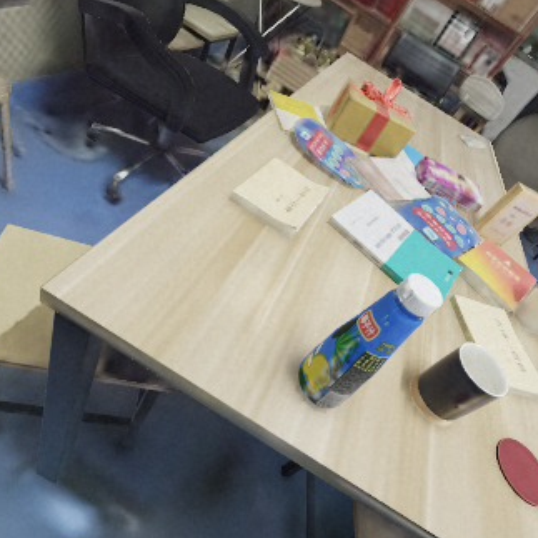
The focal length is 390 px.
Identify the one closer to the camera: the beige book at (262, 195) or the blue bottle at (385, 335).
The blue bottle is closer to the camera.
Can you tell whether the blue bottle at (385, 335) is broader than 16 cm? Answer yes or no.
no
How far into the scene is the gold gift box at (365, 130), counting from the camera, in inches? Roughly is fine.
The gold gift box at (365, 130) sits about 42 in away.
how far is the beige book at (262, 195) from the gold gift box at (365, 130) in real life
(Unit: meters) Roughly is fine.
approx 0.49 m
